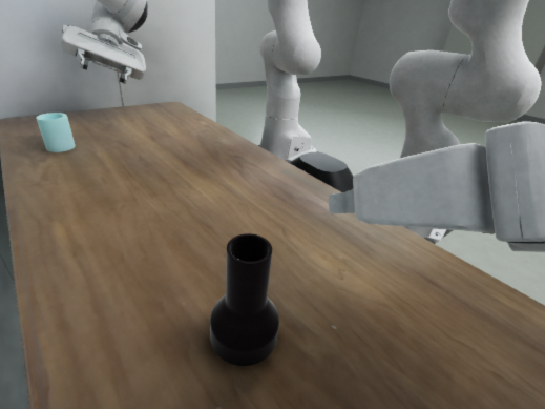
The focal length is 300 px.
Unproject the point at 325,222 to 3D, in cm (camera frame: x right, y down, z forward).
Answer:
(9.7, 3.3, 57.7)

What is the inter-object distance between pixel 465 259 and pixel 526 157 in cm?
186.1

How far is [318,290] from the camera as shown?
1.416ft

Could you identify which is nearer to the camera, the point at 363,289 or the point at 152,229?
the point at 363,289

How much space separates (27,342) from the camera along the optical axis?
32.5cm

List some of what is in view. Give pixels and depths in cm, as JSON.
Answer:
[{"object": "light blue hollow cylinder", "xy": [57, 135], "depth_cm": 70.8}]

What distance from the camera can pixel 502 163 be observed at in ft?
0.546

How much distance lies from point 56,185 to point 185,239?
0.328 meters

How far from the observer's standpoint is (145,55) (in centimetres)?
107.3

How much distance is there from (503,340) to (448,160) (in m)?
0.345

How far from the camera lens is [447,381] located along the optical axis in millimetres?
341

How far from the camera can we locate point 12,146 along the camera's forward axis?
28.79 inches

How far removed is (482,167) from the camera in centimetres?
18.1

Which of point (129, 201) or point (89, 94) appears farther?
point (89, 94)

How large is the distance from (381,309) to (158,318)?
0.291 metres

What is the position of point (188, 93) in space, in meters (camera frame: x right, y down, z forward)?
(-0.352, -0.464, 1.241)

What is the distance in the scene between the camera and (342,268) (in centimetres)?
47.5
